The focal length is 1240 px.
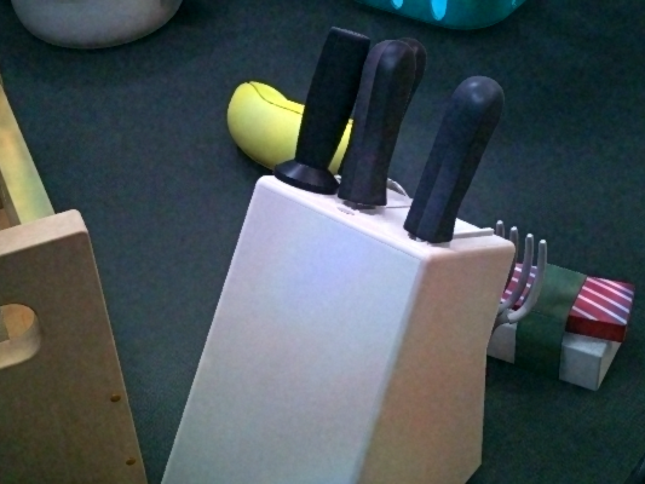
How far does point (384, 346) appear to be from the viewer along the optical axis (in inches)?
15.18

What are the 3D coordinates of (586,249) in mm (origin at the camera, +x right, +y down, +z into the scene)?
(123, 4, 579)

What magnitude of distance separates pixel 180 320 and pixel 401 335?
19.7 centimetres

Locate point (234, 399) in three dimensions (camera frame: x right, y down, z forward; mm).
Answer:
(-30, 54, 419)

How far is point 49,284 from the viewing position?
0.40m

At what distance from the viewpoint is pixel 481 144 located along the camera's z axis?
1.249 feet

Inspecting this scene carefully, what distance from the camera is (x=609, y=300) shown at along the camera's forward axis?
1.655 feet

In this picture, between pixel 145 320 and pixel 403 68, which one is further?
pixel 145 320

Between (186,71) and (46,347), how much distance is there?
325mm

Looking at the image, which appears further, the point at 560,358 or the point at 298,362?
the point at 560,358

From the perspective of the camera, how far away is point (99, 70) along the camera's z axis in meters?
0.72

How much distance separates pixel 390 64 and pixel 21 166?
0.639 feet

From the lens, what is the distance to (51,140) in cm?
67.0

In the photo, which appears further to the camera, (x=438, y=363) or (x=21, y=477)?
(x=21, y=477)

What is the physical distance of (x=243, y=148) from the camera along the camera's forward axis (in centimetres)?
62.9

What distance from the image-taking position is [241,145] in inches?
24.78

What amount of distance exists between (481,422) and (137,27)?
37.1cm
